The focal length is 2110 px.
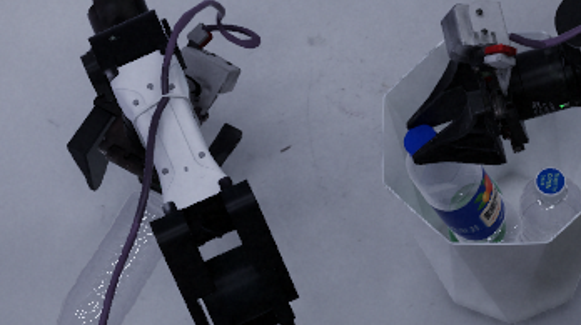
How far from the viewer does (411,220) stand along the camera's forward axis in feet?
6.348

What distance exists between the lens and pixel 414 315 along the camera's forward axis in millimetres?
2148

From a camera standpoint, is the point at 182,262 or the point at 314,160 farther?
the point at 314,160

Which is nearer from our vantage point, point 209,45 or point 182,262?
point 182,262

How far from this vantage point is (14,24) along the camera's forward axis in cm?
234.7

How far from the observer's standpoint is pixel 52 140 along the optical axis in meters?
2.284

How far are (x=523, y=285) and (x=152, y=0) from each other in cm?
58.9

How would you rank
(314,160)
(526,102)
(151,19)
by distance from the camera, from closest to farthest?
(526,102)
(151,19)
(314,160)

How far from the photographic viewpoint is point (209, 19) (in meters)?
2.316

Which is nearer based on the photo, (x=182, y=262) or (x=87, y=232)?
(x=182, y=262)

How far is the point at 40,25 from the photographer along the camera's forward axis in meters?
2.342

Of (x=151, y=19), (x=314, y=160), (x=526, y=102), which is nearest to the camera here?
(x=526, y=102)

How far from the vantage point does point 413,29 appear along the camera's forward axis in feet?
7.467

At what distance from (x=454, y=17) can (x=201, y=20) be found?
2.178 feet

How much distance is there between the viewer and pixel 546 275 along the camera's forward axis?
1.976 meters

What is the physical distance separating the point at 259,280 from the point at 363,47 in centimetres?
55.1

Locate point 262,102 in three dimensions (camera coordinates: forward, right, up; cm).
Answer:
(226.7, -3.0, 6.5)

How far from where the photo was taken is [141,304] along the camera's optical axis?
219.5cm

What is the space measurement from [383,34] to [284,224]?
0.241m

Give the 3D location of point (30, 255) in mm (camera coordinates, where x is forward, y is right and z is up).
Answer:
(2234, -275, -99)

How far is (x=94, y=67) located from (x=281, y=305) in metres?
0.288

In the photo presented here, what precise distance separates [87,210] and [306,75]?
276 millimetres

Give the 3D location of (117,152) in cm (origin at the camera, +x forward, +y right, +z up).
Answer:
(205.1, -16.8, 1.0)
